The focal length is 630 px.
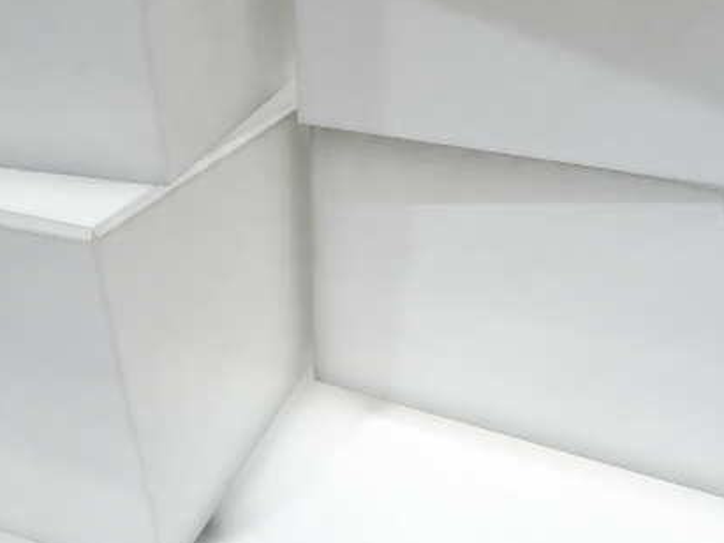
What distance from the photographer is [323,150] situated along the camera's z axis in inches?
4.60

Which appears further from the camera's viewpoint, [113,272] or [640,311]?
[640,311]

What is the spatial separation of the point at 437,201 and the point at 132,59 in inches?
2.22

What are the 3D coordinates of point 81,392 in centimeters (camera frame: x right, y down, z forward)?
(-3.7, 1.6, 8.8)

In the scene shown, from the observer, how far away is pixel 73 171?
0.084 metres

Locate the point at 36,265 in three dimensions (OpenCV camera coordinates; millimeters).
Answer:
(-38, -1, 78)

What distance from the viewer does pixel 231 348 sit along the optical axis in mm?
112

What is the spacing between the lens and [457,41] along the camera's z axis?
91 millimetres

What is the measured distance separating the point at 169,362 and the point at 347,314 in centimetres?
4.8

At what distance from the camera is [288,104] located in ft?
0.376

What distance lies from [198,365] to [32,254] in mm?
32

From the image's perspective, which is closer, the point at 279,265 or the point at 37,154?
the point at 37,154

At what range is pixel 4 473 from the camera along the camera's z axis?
0.105 meters

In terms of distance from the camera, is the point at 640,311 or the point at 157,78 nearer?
the point at 157,78

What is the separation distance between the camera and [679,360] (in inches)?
4.27

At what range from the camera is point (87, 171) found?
0.084 m

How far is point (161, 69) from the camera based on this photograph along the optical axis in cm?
7.7

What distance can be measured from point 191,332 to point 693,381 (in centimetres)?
8.7

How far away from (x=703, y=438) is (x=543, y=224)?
0.052 m

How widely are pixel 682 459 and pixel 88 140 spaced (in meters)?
0.117

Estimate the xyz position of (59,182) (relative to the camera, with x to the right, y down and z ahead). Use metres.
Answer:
(-0.038, -0.012, 0.084)
